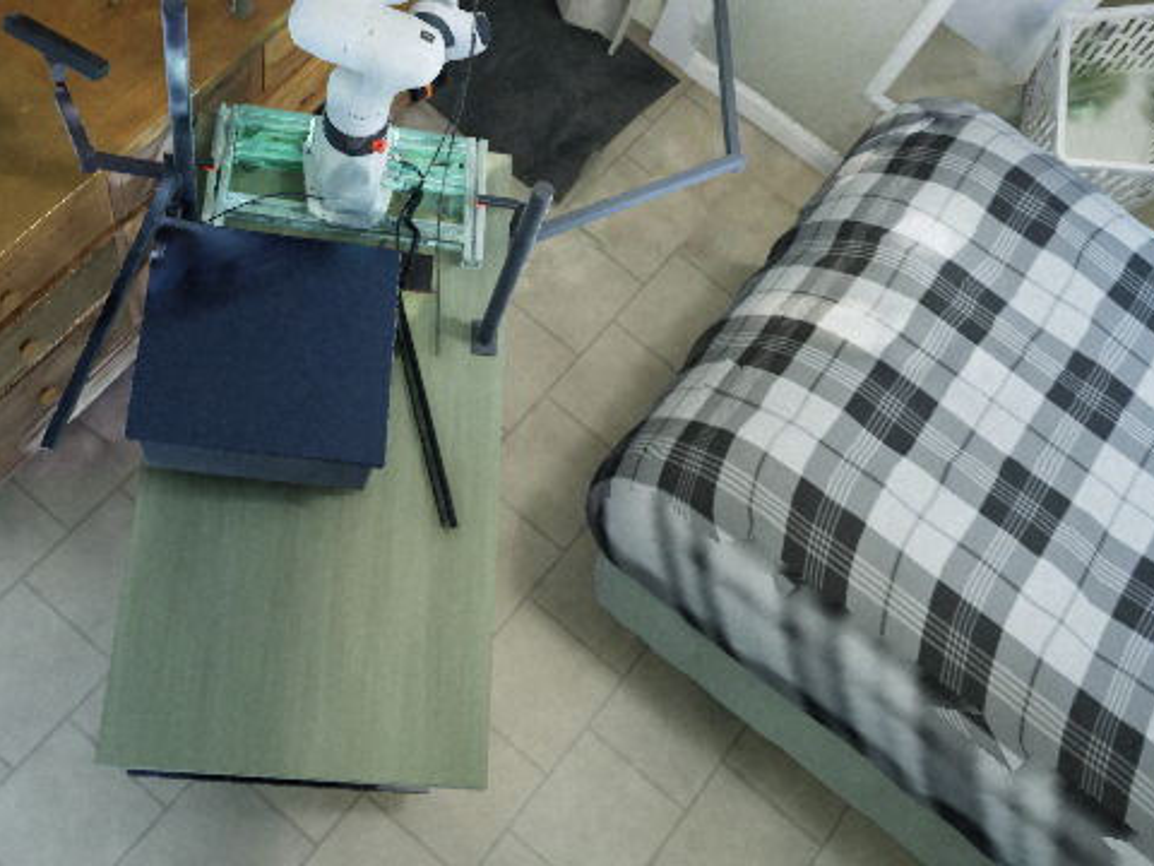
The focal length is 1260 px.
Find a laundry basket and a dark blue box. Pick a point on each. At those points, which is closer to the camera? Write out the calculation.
Laundry basket: at (1059, 104), depth ≈ 298.2 cm
Dark blue box: at (268, 325), depth ≈ 204.1 cm
Compare the depths: 204.1 < 298.2
Answer: dark blue box
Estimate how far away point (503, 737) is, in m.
2.81
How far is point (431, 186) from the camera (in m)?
2.40
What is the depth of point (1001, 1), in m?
3.21
